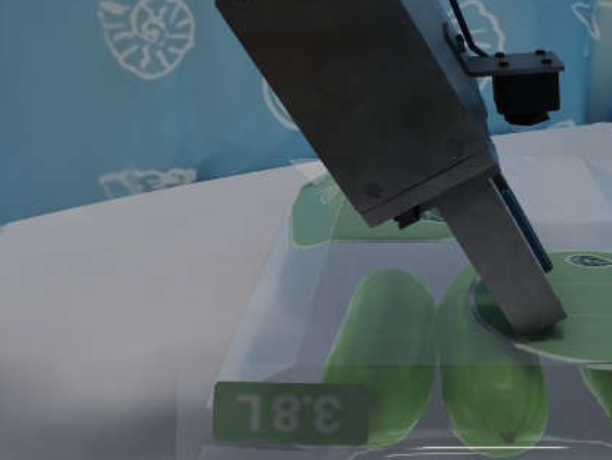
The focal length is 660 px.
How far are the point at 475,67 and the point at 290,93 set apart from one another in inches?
3.41

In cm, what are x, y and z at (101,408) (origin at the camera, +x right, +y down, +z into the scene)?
(-11.2, 9.2, 33.8)

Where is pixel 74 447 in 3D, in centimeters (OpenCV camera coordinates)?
(-12.1, 10.6, 31.3)

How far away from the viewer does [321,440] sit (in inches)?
10.07

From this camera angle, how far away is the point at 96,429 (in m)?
0.323

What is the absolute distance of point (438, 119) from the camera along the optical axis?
0.181m

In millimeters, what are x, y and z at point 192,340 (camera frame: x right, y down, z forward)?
(-68, 64, 385)

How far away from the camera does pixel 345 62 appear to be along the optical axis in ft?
0.586

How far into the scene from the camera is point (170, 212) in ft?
1.819

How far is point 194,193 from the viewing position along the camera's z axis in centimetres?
58.6

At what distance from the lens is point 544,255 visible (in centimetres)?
29.1

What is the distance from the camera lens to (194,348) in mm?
378

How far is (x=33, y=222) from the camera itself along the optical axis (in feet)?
1.879
